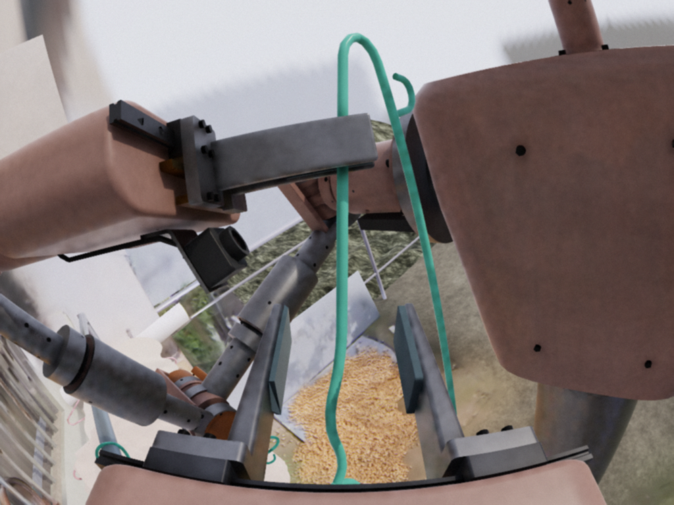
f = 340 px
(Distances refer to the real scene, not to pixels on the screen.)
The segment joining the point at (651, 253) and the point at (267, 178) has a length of twenty-five centimetres.
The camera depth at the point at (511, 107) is nineteen centimetres.
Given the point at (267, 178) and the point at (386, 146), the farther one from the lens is the point at (386, 146).
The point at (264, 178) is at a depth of fifteen centimetres.
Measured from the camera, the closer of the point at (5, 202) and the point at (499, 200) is the point at (5, 202).
